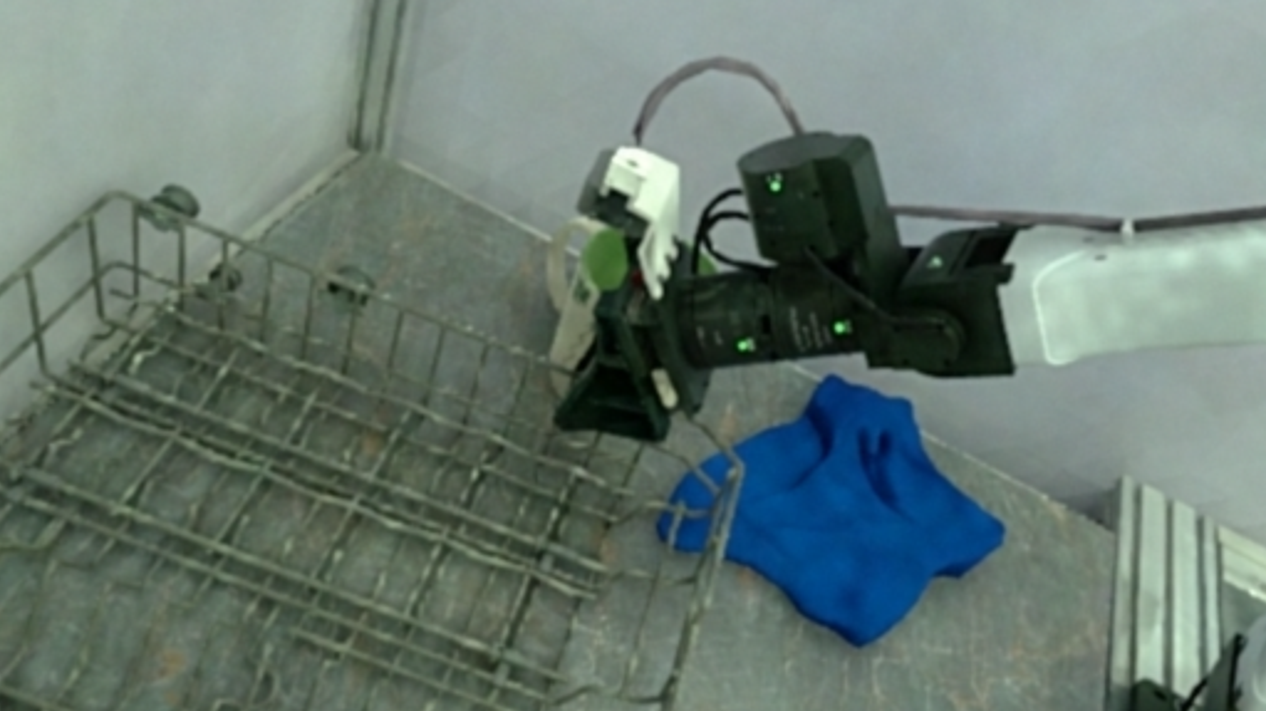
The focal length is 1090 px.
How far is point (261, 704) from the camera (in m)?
0.587
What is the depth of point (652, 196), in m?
0.599
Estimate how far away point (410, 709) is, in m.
0.619
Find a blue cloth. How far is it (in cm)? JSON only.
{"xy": [855, 531], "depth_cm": 80.2}
